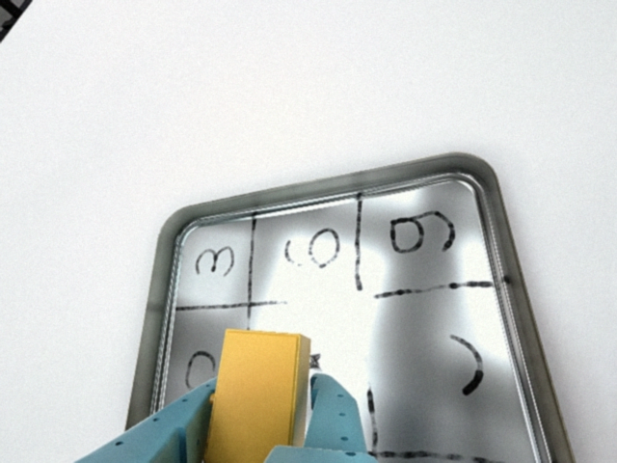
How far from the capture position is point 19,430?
0.169m

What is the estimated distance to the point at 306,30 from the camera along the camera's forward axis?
0.225 metres

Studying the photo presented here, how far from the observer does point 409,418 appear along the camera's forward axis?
0.116 m

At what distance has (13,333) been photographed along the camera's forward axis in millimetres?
199

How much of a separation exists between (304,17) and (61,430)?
0.317 metres

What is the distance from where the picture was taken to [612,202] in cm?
12.4

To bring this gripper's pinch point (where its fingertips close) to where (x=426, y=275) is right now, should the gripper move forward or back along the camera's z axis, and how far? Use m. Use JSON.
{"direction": "forward", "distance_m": 0.024}

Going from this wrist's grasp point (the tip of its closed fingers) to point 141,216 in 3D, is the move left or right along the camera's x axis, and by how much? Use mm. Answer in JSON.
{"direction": "left", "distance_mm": 107}

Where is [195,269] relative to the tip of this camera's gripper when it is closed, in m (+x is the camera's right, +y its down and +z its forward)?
(-0.057, -0.033, 0.063)

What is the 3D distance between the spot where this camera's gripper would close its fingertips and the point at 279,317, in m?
0.040

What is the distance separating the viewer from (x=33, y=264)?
219 mm

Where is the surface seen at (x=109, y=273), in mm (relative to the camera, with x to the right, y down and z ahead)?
(-132, 28, 193)

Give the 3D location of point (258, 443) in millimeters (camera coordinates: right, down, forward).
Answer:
(-13, 57, 78)

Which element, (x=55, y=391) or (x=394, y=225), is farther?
(x=55, y=391)

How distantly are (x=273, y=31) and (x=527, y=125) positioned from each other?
198 millimetres

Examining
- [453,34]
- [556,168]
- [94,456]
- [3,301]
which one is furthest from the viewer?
[3,301]

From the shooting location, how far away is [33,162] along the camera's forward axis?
272 mm

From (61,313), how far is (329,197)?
192mm

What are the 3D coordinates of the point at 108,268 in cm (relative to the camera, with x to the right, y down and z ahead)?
(-13.4, 2.5, 19.5)

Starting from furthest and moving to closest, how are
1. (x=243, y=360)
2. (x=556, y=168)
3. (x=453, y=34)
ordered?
(x=453, y=34) > (x=556, y=168) > (x=243, y=360)

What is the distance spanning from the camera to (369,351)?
128 millimetres

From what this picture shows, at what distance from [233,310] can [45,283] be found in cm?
15.7

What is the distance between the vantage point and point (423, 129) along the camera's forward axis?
0.163 metres

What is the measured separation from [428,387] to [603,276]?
0.082m

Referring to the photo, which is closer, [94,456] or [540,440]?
[94,456]

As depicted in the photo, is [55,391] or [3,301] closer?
[55,391]

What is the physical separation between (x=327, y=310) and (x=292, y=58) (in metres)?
0.185
